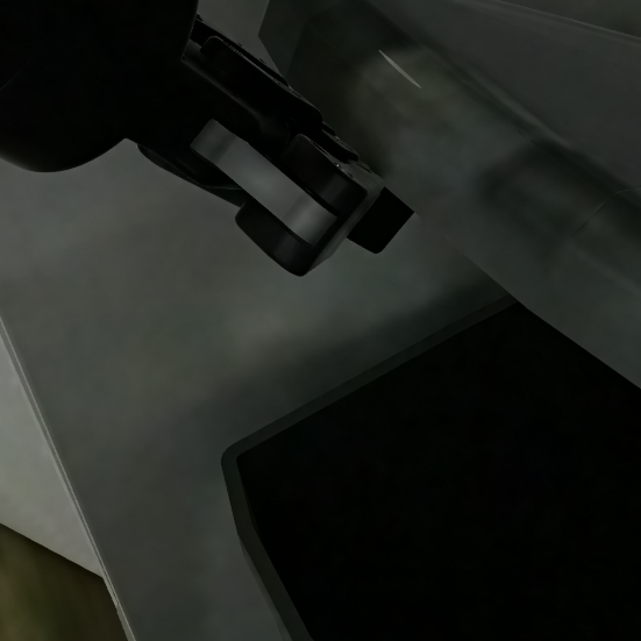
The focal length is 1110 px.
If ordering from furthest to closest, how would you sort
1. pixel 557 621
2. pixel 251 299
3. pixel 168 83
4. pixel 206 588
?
pixel 557 621
pixel 206 588
pixel 251 299
pixel 168 83

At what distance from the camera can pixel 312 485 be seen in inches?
24.80

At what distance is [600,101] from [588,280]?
0.358ft

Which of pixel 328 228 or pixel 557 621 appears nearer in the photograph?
pixel 328 228

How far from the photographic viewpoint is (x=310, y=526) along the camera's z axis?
0.653m

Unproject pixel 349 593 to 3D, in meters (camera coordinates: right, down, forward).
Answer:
(0.019, 0.179, 0.727)

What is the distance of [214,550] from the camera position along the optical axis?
0.714m

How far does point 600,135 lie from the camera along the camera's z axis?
33.8 cm

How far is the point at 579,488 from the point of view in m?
0.818

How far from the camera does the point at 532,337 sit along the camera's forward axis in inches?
26.14

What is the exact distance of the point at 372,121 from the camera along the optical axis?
1.127ft

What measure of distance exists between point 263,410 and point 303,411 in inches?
2.20

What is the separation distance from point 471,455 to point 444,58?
1.330 feet

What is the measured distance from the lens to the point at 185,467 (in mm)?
645

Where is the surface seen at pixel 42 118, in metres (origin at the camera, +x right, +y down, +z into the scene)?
(-0.060, -0.044, 0.239)

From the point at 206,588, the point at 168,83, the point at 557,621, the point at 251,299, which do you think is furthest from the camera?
the point at 557,621

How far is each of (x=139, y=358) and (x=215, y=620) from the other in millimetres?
275

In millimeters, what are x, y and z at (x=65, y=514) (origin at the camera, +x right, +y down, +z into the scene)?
(-258, 196, 1121)

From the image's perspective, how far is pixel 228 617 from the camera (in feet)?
2.543

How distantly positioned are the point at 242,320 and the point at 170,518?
0.155m

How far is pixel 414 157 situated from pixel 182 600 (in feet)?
1.588

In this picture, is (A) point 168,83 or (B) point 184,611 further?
(B) point 184,611
